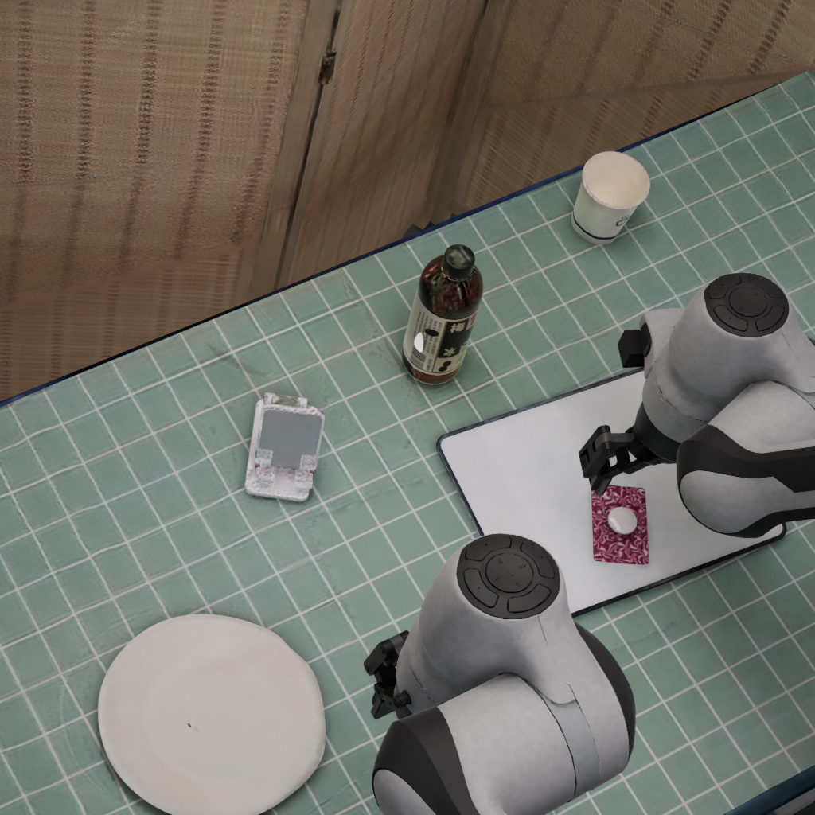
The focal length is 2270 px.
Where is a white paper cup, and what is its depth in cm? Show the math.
Location: (598, 215)
Opposite edges: (576, 231), (633, 157)
Size in the image = √((633 − 576)² + (231 − 157)²) = 93 px
Actual size ≈ 10.0 cm
Depth = focal length × actual size / size in the image = 2270 × 10.0 / 93 = 244.1 cm
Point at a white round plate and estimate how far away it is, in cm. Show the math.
Location: (204, 680)
Opposite edges: (98, 714), (324, 714)
Size in the image = 324 − 98 = 226 px
Actual size ≈ 20.6 cm
Depth = focal length × actual size / size in the image = 2270 × 20.6 / 226 = 206.9 cm
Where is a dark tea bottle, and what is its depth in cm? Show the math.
Location: (446, 310)
Opposite edges: (410, 312), (472, 330)
Size in the image = √((472 − 410)² + (330 − 312)²) = 65 px
Actual size ≈ 6.3 cm
Depth = focal length × actual size / size in the image = 2270 × 6.3 / 65 = 220.0 cm
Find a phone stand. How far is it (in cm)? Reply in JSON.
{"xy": [287, 421], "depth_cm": 213.8}
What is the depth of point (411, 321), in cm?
222.9
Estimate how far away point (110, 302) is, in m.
2.715
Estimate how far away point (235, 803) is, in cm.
203.3
